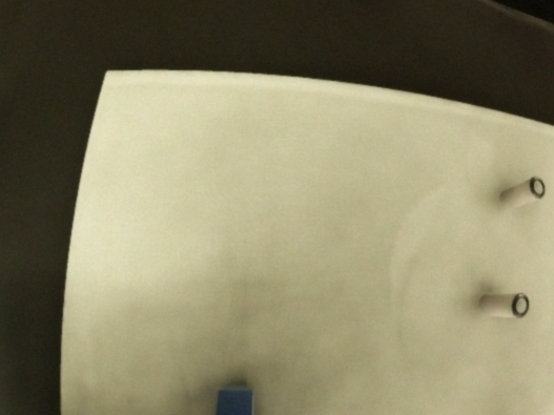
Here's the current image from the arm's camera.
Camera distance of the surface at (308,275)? about 10.7 centimetres
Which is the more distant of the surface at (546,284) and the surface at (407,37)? the surface at (407,37)
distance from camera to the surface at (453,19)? about 13.6 centimetres
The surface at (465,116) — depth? about 12.4 centimetres
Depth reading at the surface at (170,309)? about 10.2 centimetres
